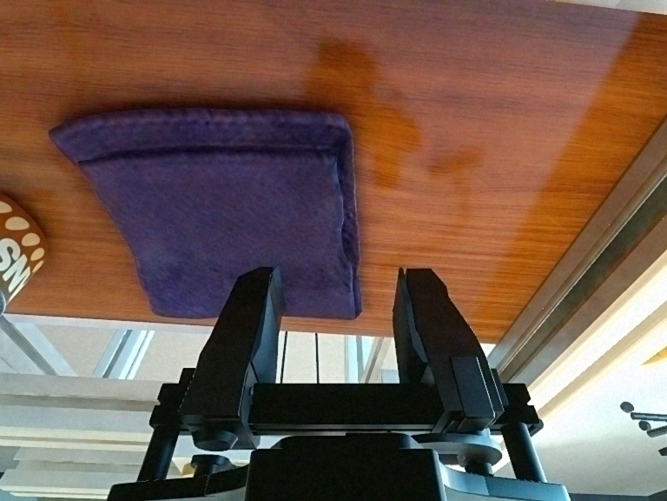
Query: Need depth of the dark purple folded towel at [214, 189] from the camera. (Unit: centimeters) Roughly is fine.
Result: ~13 cm
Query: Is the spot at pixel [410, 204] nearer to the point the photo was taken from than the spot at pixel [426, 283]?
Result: no
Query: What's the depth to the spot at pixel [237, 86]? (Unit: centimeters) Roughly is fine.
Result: ~12 cm
